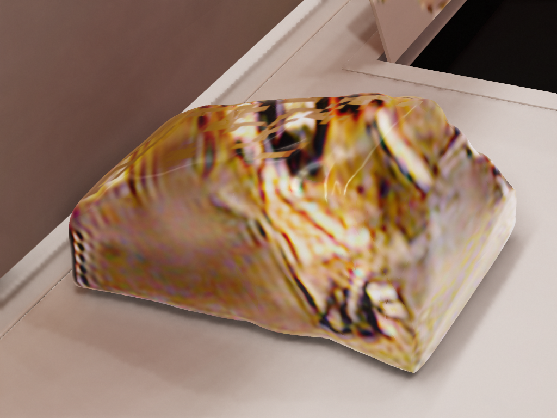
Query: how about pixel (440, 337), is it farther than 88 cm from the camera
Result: No.
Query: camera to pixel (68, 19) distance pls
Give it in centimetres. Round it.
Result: Approx. 43 cm.
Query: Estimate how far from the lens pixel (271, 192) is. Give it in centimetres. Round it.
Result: Approx. 40 cm.
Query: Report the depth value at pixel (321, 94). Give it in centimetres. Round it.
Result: Approx. 57 cm.
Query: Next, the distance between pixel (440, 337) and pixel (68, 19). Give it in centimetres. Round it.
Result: Approx. 18 cm.
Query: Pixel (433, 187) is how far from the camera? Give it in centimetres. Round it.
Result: Approx. 41 cm.
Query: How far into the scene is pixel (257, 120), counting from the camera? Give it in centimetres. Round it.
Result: Approx. 44 cm.
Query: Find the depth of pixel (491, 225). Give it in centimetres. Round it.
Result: Approx. 44 cm.
